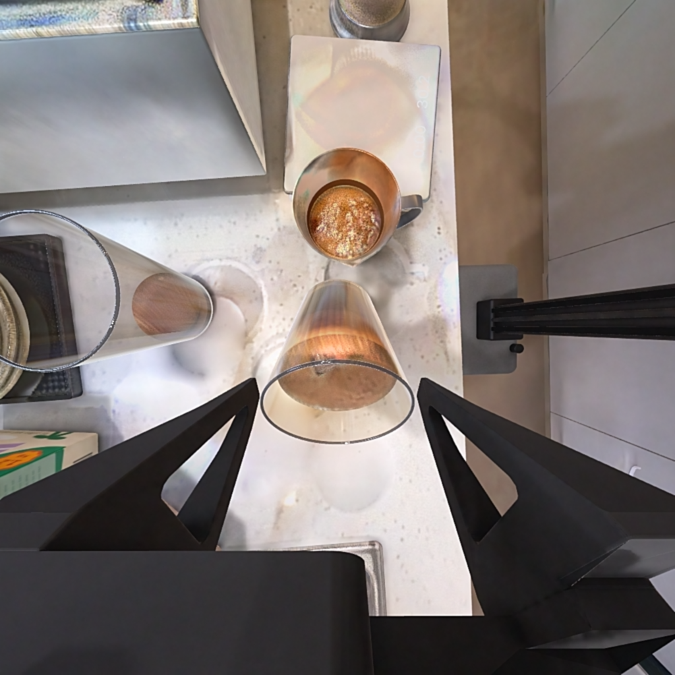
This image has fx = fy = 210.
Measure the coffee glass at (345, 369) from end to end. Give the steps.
Actual span ≈ 7.2 cm
Opposite edges: (284, 342), (415, 400)
Span in pixels = √((415 - 284)² + (400 - 342)²) = 143 px
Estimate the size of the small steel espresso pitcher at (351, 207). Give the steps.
Actual span ≈ 7.4 cm
Opposite edges: (307, 163), (387, 243)
Span in pixels = √((387 - 307)² + (243 - 163)²) = 113 px
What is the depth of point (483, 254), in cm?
104.5
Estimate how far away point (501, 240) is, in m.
1.042
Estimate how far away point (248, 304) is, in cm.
19.4
